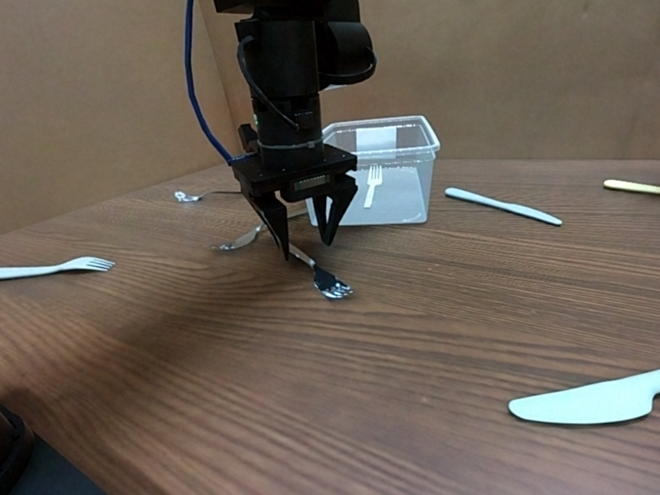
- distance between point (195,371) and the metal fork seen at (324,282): 13 centimeters.
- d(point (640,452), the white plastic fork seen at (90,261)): 52 centimeters.
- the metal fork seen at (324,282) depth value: 32 centimeters.
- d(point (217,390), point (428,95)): 67 centimeters.
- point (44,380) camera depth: 25 centimeters.
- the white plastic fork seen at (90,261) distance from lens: 41 centimeters.
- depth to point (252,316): 29 centimeters.
